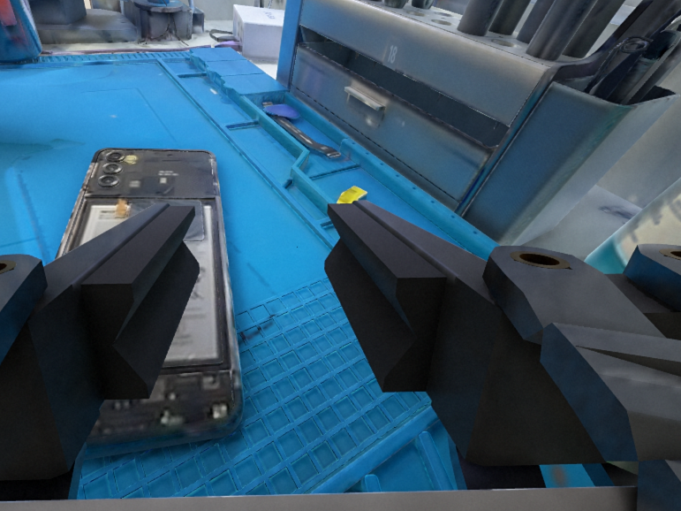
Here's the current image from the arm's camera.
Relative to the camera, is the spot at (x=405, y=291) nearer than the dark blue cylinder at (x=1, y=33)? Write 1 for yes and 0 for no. 1
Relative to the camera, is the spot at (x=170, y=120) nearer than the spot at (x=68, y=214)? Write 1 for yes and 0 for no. 0
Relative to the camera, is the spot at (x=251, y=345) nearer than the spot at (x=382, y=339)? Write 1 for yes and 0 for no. 0
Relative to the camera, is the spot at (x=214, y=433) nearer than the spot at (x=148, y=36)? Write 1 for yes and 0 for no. 1
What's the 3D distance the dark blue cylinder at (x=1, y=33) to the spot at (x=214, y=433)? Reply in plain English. Straight line: 356 mm.
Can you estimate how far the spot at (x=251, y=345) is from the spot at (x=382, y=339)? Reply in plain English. Estimated: 80 mm.
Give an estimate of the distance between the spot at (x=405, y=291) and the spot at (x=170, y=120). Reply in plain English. Somewhere around 254 mm.
